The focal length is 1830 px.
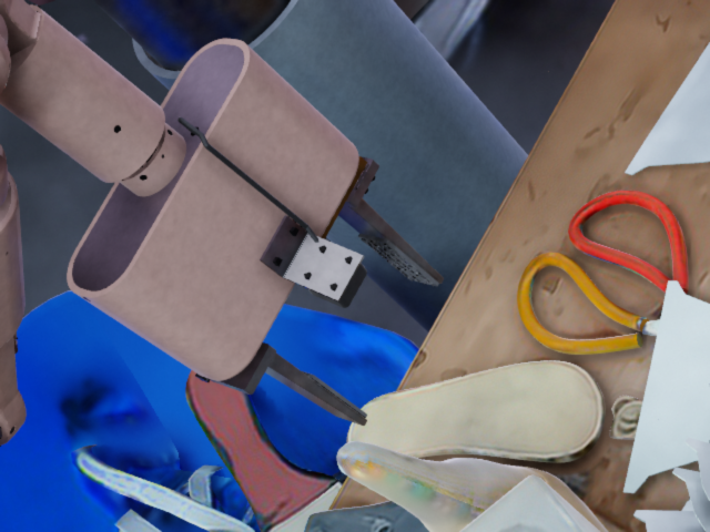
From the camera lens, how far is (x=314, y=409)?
1489 millimetres

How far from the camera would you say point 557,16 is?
2368mm

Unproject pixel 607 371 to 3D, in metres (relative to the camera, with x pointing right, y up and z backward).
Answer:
(0.155, -0.065, -1.120)

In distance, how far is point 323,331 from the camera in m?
1.408

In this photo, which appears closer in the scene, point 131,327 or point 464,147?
point 131,327

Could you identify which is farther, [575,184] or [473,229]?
[473,229]

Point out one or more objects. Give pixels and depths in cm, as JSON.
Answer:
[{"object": "scissors", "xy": [526, 295], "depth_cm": 117.6}, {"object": "cream insole", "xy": [486, 402], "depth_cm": 115.1}]

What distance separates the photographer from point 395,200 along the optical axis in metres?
1.473

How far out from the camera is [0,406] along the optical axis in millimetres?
993

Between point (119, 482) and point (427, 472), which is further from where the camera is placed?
point (119, 482)

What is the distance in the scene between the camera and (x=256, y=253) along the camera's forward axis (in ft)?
3.045

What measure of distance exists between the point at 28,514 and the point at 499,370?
2.022 ft

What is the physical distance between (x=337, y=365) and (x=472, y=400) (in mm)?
280

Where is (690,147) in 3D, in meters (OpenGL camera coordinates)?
(0.215, 0.076, -1.171)

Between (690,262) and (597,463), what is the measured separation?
0.141 m

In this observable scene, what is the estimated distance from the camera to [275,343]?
4.803 feet

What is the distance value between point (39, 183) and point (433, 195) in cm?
144.1

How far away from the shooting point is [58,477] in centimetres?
163.3
